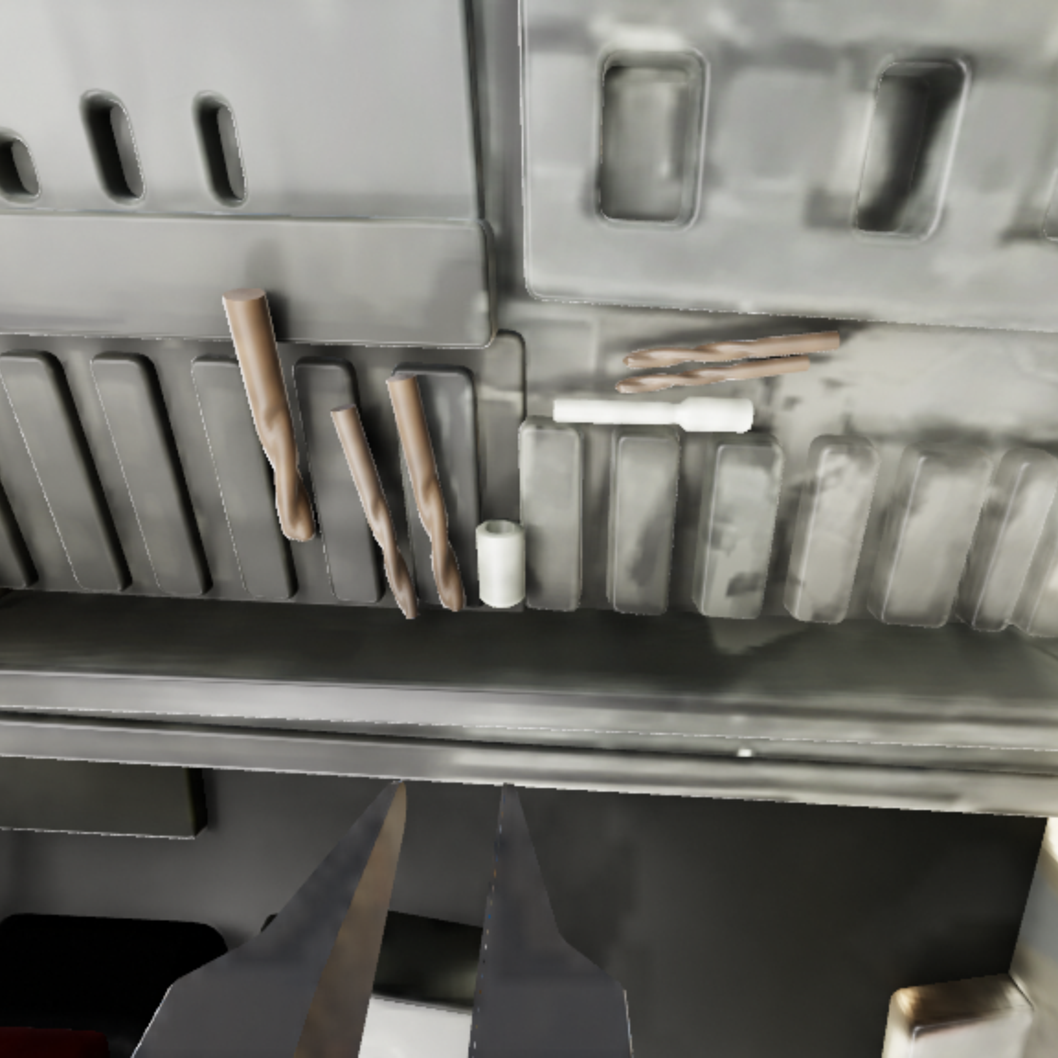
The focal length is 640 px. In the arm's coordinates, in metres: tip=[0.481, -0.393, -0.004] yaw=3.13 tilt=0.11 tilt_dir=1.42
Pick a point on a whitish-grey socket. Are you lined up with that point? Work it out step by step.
Whitish-grey socket: at (498, 562)
Where the gripper would land: (492, 584)
Error right in the picture ≈ 0.003 m
Error up in the picture ≈ 0.011 m
Picture right, in the arm's axes = (cos(yaw), sin(yaw)) = (cos(3.13), sin(3.13)) = (-1.000, 0.012)
Picture up, in the arm's axes = (-sin(yaw), cos(yaw)) = (-0.012, -1.000)
Move = error right × picture right + error up × picture up = 0.003 × (-1.000, 0.012) + 0.011 × (-0.012, -1.000) = (-0.003, -0.011) m
Target = tip + move = (0.481, -0.393) + (-0.003, -0.011) = (0.478, -0.404) m
Distance to move = √((-0.003)² + (-0.011)²) = 0.011 m
Lined up (within 0.02 m)? 0.011 < 0.02, so yes
